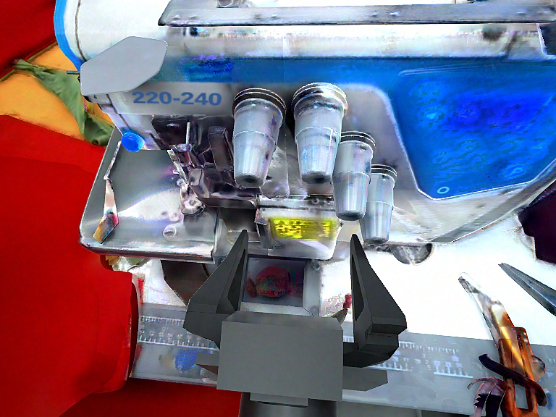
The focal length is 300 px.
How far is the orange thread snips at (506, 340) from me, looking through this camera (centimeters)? 27.3 centimetres
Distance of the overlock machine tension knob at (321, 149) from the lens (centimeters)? 13.7 centimetres
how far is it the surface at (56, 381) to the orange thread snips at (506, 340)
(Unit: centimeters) 40.4 centimetres
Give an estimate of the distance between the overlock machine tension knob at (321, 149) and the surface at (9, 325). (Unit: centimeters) 34.5 centimetres
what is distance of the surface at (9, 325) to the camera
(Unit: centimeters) 28.8 centimetres
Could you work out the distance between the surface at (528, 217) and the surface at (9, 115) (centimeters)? 67.5 centimetres
